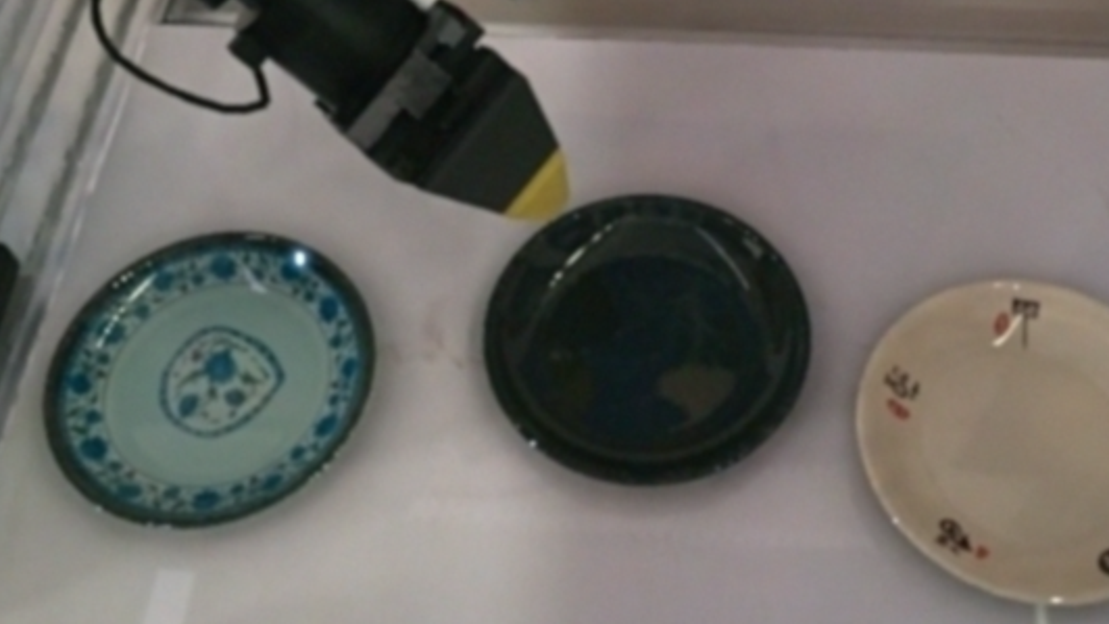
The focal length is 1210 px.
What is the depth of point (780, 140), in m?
0.636
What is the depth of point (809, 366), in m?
0.570
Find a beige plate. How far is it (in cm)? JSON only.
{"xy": [974, 464], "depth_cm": 53.7}
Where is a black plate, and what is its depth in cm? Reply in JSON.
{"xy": [670, 389], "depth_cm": 55.9}
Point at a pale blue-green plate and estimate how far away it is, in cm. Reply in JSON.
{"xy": [276, 397], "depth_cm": 56.3}
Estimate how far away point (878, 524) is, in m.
0.531
